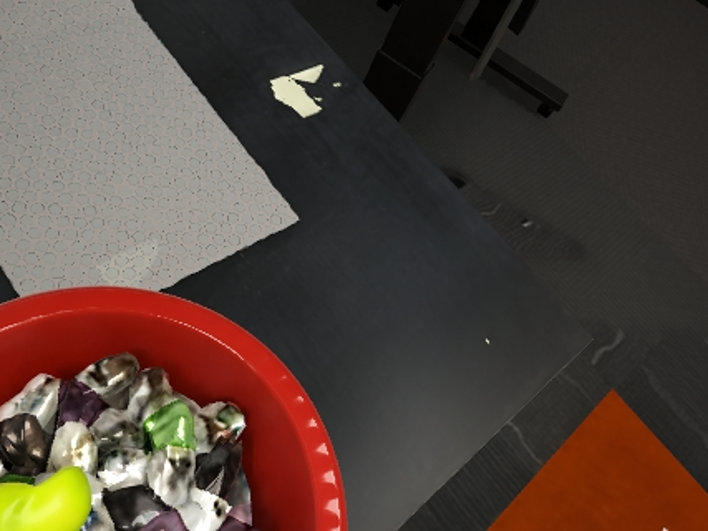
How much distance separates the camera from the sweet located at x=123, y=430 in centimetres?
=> roughly 24 cm
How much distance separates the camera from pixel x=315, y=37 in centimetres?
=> roughly 65 cm
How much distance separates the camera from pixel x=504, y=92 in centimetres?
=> roughly 193 cm
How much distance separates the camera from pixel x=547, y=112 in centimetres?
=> roughly 190 cm
